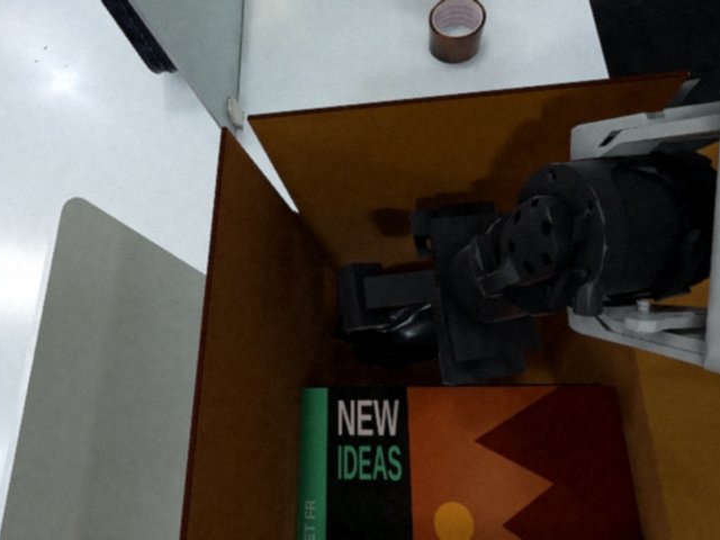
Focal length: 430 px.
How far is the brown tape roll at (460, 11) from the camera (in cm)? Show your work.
Real size: about 8.3 cm
Opposite edges: (428, 32), (483, 32)
Size in the image = 483 - 428 = 55 px
Distance from the camera = focal length * real size / size in the image = 430 * 8.3 / 55 = 64.9 cm
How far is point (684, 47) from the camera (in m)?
1.462
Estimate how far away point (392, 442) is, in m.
0.376
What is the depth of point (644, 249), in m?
0.166
